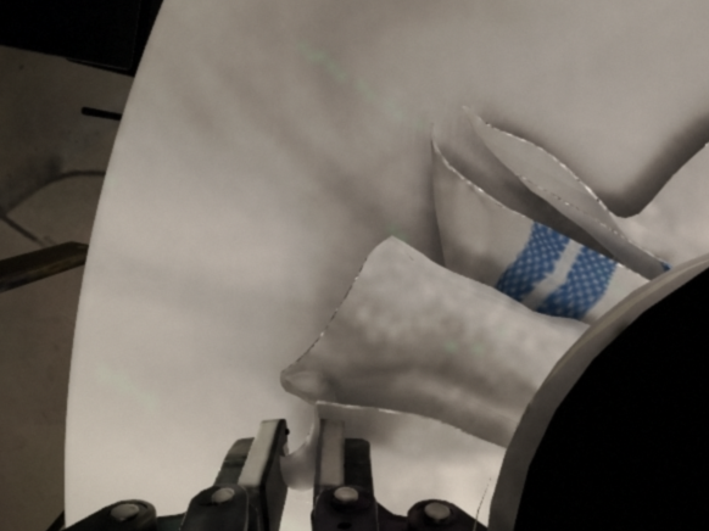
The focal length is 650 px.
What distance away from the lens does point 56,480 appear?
1.068 m

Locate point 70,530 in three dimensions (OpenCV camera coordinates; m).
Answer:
(-0.053, 0.050, 0.122)

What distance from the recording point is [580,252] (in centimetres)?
15.9

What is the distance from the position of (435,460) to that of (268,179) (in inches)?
3.84

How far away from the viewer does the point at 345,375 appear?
0.561ft

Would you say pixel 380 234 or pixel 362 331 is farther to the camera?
pixel 380 234

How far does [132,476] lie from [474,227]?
152 millimetres

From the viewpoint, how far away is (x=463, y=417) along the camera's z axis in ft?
0.570

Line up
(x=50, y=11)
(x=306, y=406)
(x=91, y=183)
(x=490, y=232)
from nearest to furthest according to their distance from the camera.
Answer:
(x=490, y=232)
(x=306, y=406)
(x=50, y=11)
(x=91, y=183)

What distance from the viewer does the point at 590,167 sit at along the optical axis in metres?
0.188

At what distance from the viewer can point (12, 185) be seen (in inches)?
38.51

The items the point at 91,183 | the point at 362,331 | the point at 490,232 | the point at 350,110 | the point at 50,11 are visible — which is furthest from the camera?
the point at 91,183

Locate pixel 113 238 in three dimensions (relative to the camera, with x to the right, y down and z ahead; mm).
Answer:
(-79, -9, 214)

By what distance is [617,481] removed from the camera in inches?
0.65

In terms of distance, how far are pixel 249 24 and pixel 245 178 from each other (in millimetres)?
46

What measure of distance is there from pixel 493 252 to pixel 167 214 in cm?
10.5

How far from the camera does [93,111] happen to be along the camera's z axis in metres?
0.337

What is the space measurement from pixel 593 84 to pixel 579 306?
65mm

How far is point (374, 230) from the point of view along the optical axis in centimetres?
20.1

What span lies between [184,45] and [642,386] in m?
0.201

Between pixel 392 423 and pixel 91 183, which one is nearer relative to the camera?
pixel 392 423

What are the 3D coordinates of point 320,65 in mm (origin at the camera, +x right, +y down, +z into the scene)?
(-10, -60, 193)

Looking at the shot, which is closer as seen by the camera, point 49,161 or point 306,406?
point 306,406
